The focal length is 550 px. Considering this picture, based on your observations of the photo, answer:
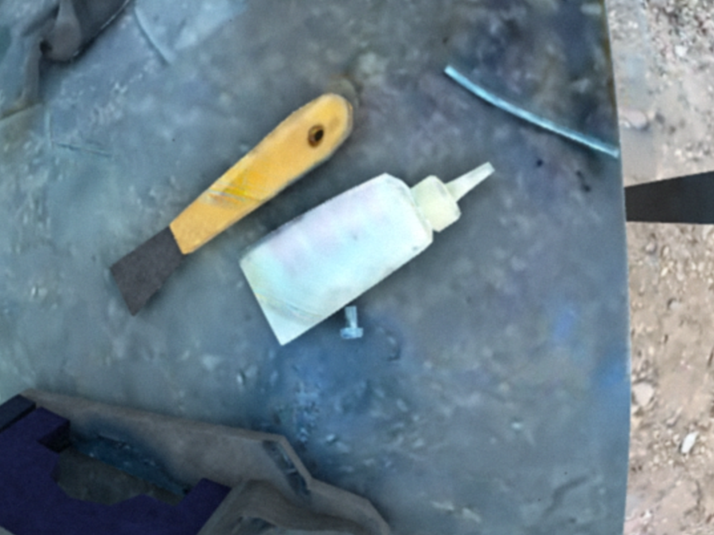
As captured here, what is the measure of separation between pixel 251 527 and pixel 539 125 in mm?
222

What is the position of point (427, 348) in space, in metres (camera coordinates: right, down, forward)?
(0.033, 0.038, 0.252)

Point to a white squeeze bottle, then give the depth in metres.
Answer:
(372,242), 0.231 metres

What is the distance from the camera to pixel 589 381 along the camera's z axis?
23.9 centimetres

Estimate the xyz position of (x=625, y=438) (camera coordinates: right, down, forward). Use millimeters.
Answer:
(131, 83, 238)

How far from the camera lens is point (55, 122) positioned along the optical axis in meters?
0.280

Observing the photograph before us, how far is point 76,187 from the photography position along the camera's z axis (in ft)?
0.920

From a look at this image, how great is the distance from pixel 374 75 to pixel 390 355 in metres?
0.131

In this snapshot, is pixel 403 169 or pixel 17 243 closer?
pixel 403 169

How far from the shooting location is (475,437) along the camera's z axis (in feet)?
0.825

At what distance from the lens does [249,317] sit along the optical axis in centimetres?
26.7

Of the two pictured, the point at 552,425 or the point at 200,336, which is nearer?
the point at 552,425

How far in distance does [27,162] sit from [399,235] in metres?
0.228

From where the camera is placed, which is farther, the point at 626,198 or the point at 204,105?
the point at 626,198

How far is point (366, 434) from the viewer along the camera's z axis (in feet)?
0.858

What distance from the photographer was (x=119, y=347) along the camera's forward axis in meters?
0.283

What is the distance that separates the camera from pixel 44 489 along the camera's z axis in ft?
0.701

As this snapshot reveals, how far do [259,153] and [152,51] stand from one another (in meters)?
0.092
